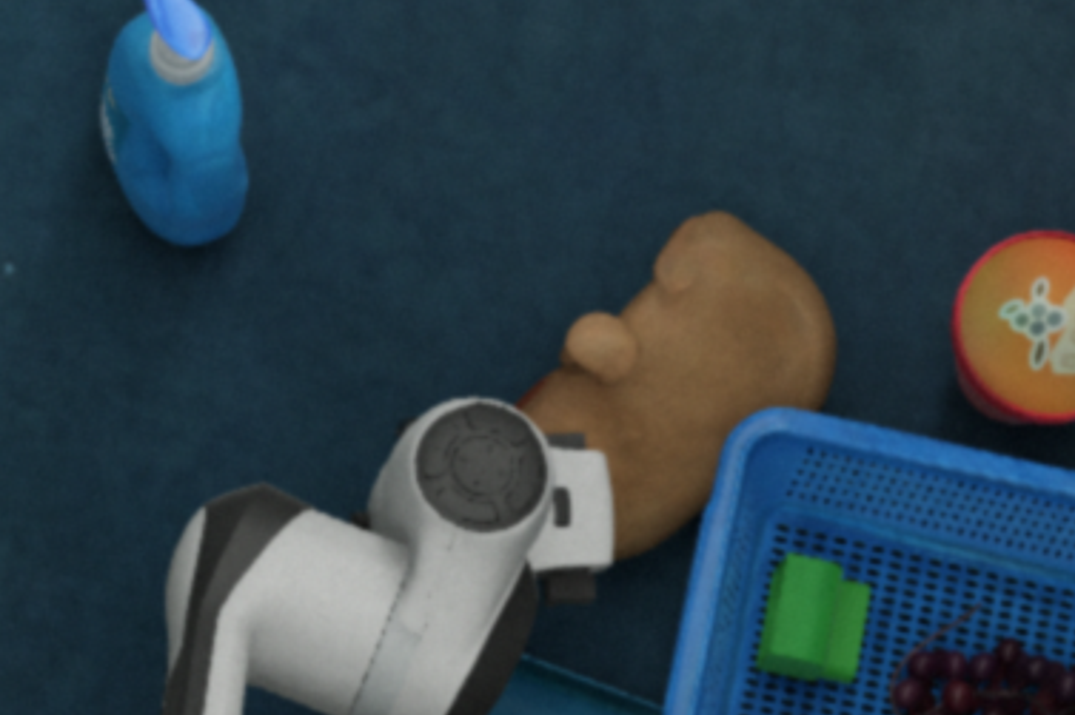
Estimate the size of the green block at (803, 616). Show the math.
True size ≈ 5.9 cm
Endpoints: (767, 610), (863, 628)
Size in the image = sqrt((863 - 767)^2 + (628 - 610)^2) = 98 px
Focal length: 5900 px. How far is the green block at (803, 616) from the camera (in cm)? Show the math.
Depth = focal length * true size / size in the image = 5900 * 5.9 / 98 = 355.2 cm
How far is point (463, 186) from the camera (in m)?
3.645
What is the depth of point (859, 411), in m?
3.628
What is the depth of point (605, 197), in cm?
364.9
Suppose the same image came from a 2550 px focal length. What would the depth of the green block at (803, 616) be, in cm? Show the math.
Depth = focal length * true size / size in the image = 2550 * 5.9 / 98 = 153.5 cm
